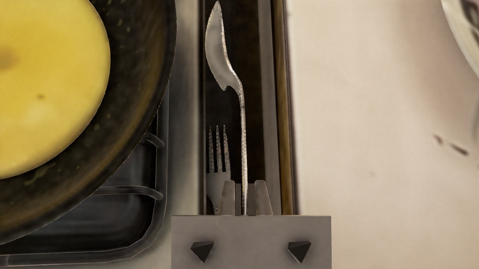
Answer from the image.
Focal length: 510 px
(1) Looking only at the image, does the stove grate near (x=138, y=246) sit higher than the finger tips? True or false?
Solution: false
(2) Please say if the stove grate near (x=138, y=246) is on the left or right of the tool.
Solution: left
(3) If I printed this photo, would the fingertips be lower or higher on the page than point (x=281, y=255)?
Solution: higher
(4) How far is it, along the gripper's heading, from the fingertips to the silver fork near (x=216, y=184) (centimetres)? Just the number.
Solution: 23
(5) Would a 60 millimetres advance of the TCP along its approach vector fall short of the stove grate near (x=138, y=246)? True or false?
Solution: true
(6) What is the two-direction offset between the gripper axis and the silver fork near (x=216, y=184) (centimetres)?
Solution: 2 left and 10 down
